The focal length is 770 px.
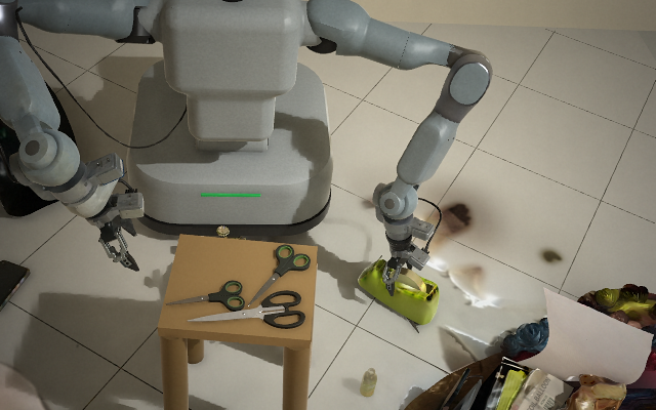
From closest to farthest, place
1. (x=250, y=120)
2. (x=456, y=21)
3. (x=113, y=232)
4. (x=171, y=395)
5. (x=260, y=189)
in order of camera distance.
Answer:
(x=113, y=232)
(x=171, y=395)
(x=250, y=120)
(x=260, y=189)
(x=456, y=21)

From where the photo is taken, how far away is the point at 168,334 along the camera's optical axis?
149.0 centimetres

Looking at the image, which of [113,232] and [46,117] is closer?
[46,117]

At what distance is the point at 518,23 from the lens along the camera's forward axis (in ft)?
10.38

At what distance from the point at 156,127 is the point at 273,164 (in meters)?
0.35

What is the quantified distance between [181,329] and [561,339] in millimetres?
893

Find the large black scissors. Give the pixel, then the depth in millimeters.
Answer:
[268,305], 1523 millimeters

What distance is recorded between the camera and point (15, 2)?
1.40 metres

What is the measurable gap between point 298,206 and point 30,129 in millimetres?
963

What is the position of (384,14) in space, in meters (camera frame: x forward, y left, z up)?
(3.086, -0.228, 0.760)

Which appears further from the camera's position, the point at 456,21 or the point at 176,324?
the point at 456,21

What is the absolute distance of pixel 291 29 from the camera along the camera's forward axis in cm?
165.8

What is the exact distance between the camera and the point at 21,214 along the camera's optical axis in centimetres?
219.7

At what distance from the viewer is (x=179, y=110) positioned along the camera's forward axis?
2209 millimetres

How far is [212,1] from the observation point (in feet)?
5.40

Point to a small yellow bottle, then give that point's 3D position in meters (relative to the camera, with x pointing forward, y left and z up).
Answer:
(368,388), at (1.890, -0.099, -0.451)

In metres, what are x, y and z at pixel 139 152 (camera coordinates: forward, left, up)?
(2.095, 0.511, 0.143)

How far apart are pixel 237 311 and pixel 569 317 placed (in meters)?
0.79

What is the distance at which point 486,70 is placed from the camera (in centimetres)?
167.3

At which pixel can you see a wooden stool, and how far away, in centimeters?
(196, 274), 157.1 centimeters
